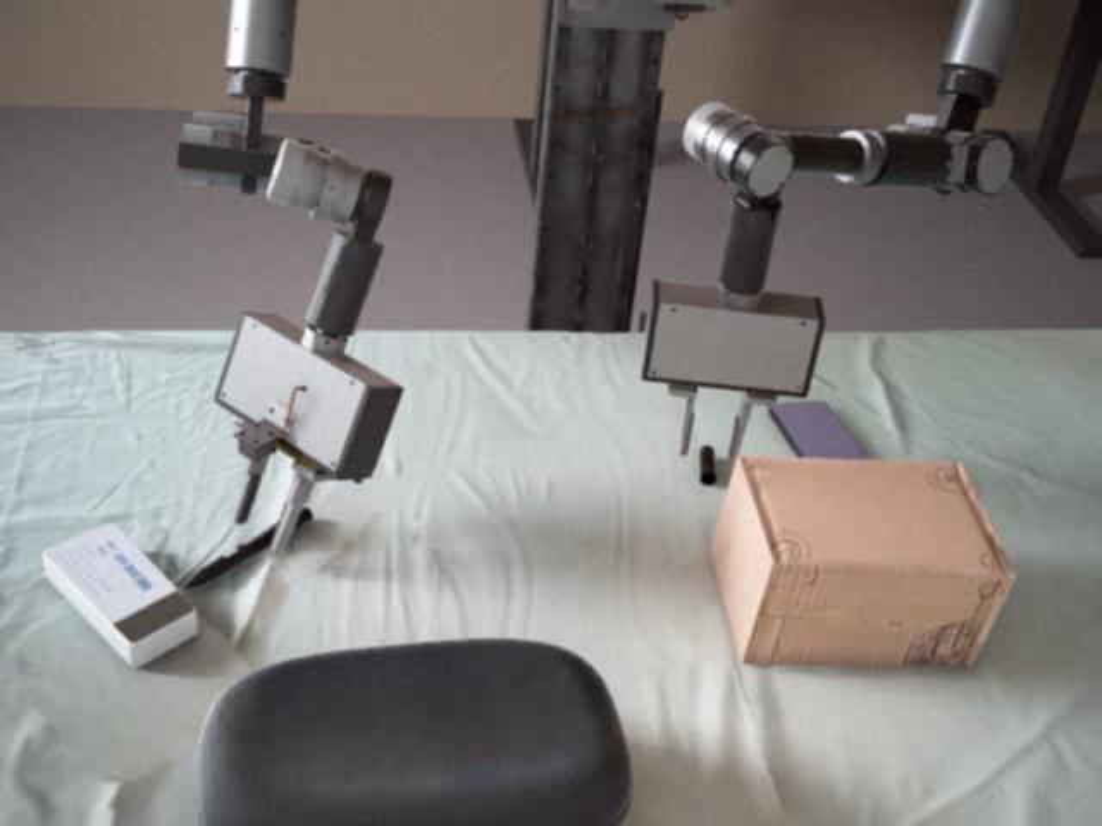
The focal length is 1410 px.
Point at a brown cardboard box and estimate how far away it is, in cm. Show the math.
Location: (877, 554)
Edge pixels: (712, 560), (1010, 560)
Size in the image = 1010 - 712 = 298 px
True size ≈ 24.8 cm
Distance from the camera = focal length · true size / size in the image = 1410 · 24.8 / 298 = 117.3 cm
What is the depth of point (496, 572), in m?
1.22
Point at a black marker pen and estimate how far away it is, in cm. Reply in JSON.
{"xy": [245, 554], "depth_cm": 119.7}
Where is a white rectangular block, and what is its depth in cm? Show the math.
Location: (111, 568)
Edge pixels: (89, 622), (152, 562)
Size in the image = √((152 - 89)² + (622 - 562)²) = 87 px
True size ≈ 6.8 cm
Distance from the camera = focal length · true size / size in the image = 1410 · 6.8 / 87 = 110.2 cm
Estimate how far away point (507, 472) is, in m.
1.34
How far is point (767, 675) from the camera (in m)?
1.15
